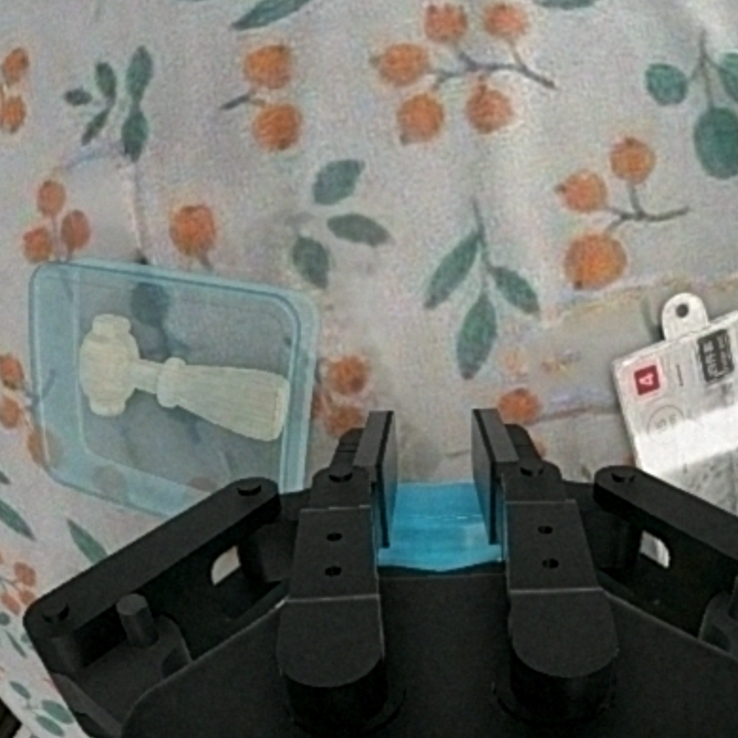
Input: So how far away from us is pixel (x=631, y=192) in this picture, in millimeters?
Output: 228 mm
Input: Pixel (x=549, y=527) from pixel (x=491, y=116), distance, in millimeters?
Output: 201 mm
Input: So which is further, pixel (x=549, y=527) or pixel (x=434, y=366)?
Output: pixel (x=434, y=366)
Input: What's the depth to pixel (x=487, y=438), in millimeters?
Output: 131 mm
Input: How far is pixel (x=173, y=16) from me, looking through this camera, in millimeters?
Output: 227 mm
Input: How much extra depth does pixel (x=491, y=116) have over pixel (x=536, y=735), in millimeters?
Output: 175 mm
